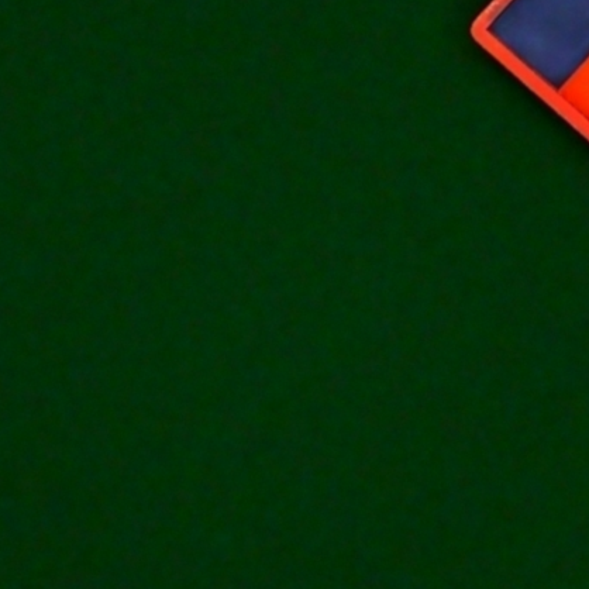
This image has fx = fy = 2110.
Prompt: What's the distance to pixel (316, 476) from the camera position?
Response: about 0.607 metres

Prompt: What's the distance to pixel (278, 210) from the camera position?
Response: about 0.617 metres

Prompt: What's the distance to pixel (412, 97) from the camera position?
Response: about 0.612 metres

Prompt: What's the distance to pixel (121, 106) from the camera position?
Response: about 0.629 metres

